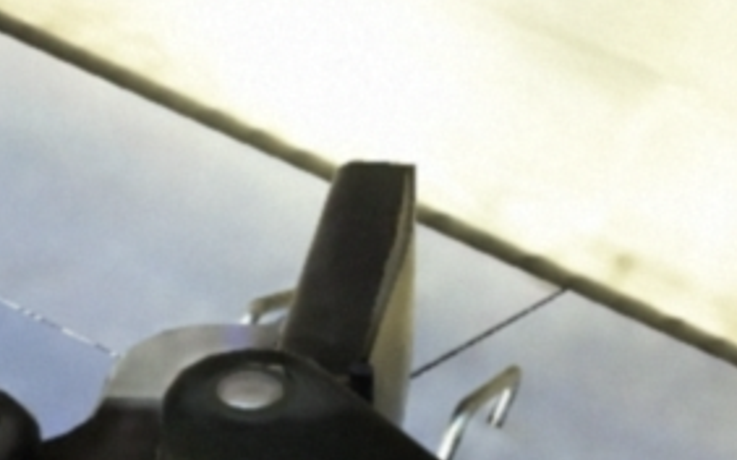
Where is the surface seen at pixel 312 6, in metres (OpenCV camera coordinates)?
(-0.040, -0.160, 1.259)

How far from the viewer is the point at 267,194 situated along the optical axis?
1.016 m

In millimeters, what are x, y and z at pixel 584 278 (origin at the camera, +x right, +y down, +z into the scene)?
(151, 34, 1217)

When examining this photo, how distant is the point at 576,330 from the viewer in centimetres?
98.5

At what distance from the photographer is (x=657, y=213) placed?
3.938 ft

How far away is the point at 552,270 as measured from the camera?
1.223m

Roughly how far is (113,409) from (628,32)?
1104 mm

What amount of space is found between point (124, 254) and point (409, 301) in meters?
0.608

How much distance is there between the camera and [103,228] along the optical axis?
76.9 cm

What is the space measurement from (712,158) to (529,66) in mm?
143

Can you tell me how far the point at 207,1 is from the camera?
1280 mm

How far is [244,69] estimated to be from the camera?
50.21 inches

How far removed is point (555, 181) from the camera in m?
1.219

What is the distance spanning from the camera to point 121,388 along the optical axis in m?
0.125

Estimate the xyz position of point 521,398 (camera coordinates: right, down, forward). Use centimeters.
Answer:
(6.7, 7.4, 76.7)
